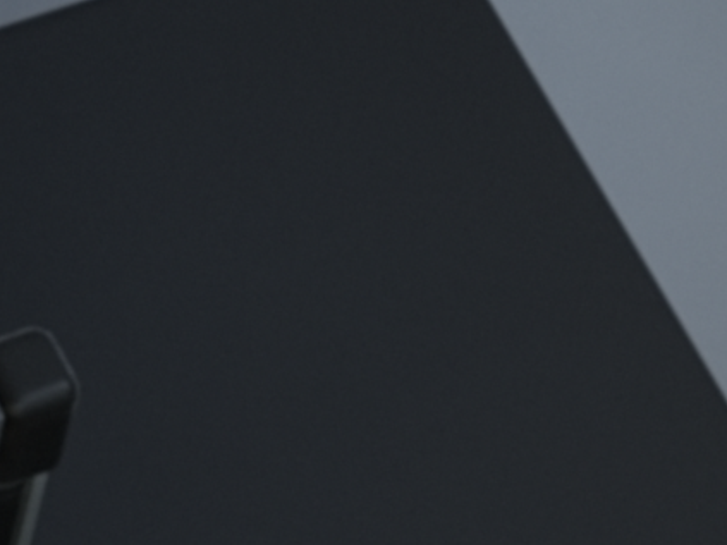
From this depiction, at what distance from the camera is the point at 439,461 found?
148.8 cm

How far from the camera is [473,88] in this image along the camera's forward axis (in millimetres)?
1545

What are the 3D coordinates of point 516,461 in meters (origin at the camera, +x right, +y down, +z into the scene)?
(0.033, 0.041, 1.492)

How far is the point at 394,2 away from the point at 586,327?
0.094 metres

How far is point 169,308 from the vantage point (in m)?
1.498

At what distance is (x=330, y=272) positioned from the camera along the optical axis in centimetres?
151.1

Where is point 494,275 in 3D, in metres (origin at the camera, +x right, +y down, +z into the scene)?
(0.029, 0.001, 1.518)

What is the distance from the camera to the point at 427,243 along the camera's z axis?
151.9 cm

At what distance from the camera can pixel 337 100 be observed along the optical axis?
5.041ft

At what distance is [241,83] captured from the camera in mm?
1534

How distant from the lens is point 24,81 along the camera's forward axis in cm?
152.5

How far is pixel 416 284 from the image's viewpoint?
1513mm

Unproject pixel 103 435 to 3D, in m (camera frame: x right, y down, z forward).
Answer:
(-0.056, 0.035, 1.477)
